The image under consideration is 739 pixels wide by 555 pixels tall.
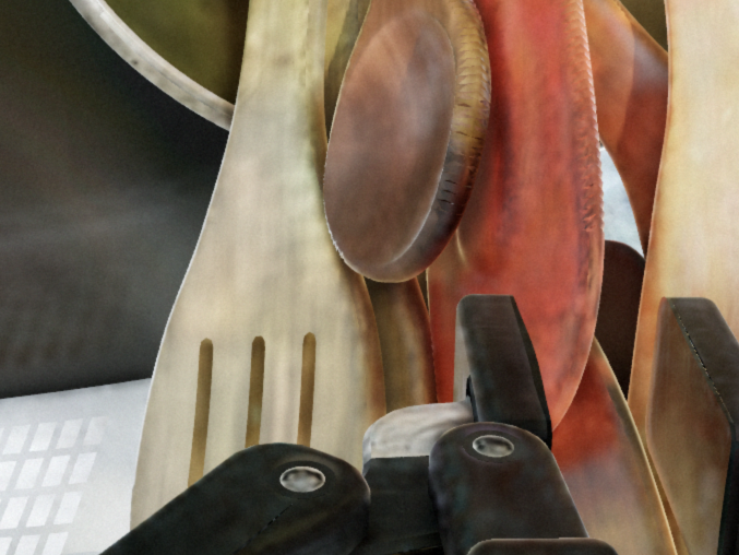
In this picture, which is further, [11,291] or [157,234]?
[11,291]

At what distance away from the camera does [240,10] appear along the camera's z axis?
0.295 m

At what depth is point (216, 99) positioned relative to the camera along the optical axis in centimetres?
27.4

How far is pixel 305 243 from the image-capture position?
0.823 ft

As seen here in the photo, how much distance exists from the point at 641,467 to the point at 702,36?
0.079 meters

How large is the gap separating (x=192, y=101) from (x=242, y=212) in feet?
0.090

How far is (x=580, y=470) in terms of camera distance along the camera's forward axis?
217 mm

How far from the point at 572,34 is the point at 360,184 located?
5.4cm

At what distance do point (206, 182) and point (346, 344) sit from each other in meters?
0.282

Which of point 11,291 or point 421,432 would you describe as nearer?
point 421,432

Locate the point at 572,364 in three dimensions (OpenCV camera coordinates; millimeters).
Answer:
(31, 13, 201)

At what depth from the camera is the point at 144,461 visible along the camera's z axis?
268 mm

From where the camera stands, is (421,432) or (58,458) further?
(58,458)

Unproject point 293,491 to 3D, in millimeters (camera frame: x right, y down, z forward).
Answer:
(-7, 19, 117)

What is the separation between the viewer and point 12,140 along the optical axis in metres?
0.508

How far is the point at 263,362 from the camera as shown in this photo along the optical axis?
0.851 ft

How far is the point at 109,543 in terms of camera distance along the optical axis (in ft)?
1.778
